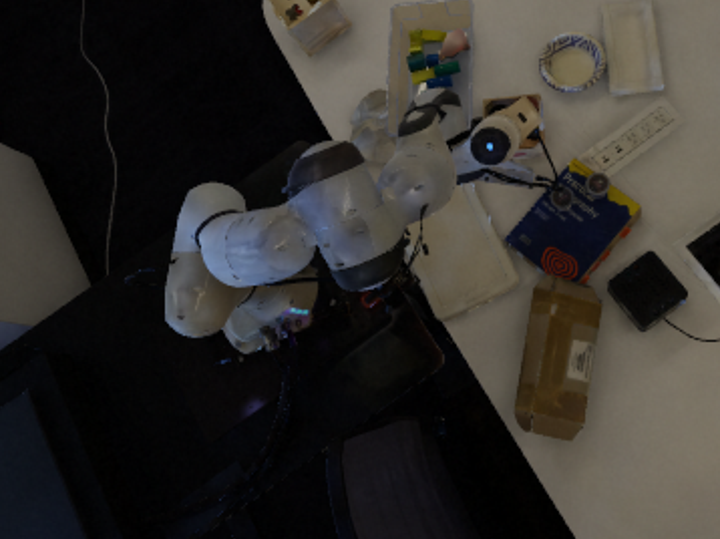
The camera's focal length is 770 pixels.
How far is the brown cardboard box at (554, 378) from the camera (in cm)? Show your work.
Real span ≈ 31.2 cm
Opposite edges: (545, 436), (571, 280)
Span in pixels = √((571 - 545)² + (436 - 280)²) = 158 px
Depth = focal length × real span / span in pixels = 770 × 31.2 / 158 = 152.1 cm
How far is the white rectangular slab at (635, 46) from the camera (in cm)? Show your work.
Real span ≈ 11.7 cm
Opposite edges: (605, 51), (657, 44)
Span in pixels = √((657 - 605)² + (51 - 44)²) = 52 px
Depth = focal length × real span / span in pixels = 770 × 11.7 / 52 = 173.2 cm
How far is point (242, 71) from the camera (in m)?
2.910
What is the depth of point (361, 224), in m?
1.058
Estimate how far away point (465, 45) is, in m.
1.879
